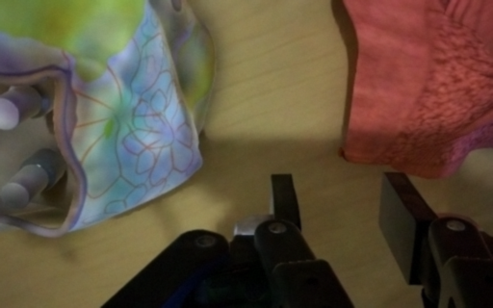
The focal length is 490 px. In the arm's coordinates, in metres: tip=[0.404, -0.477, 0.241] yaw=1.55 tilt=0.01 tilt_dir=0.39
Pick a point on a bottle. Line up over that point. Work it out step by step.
Bottle: pixel (34, 177)
Going straight down, the gripper lands at: (298, 97)
Error right in the image ≈ -0.139 m
Error up in the image ≈ -0.020 m
Image right, in the arm's axes = (cos(yaw), sin(yaw)) = (cos(1.55), sin(1.55)) = (0.021, 1.000)
Image up, in the arm's axes = (-sin(yaw), cos(yaw)) = (-1.000, 0.021)
Move = error right * image right + error up * image up = -0.139 * (0.021, 1.000) + (-0.020) * (-1.000, 0.021) = (0.017, -0.139) m
Goal = tip + move = (0.404, -0.477) + (0.017, -0.139) = (0.421, -0.616) m
Distance to move = sqrt(0.017^2 + (-0.139)^2) = 0.140 m
Lined up to begin with (within 0.02 m)? 0.140 >= 0.02, so no
